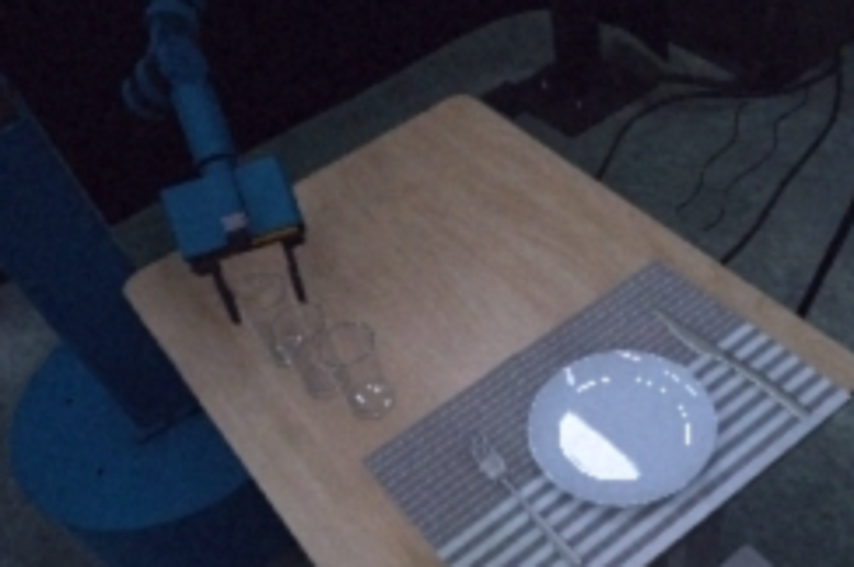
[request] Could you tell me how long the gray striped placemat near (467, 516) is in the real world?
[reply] 44.7 centimeters
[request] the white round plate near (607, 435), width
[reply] 20.2 centimeters
